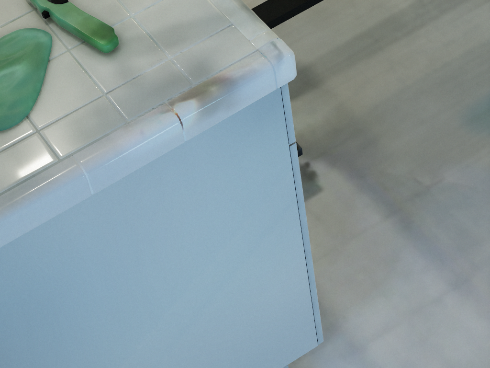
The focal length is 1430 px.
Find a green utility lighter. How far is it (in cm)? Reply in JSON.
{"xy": [65, 12], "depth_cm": 216.2}
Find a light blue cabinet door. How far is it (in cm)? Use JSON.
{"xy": [307, 252], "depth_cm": 247.6}
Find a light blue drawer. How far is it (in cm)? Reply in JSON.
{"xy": [291, 125], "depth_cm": 221.3}
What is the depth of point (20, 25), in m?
2.18
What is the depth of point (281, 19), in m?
3.17
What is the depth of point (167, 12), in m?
2.17
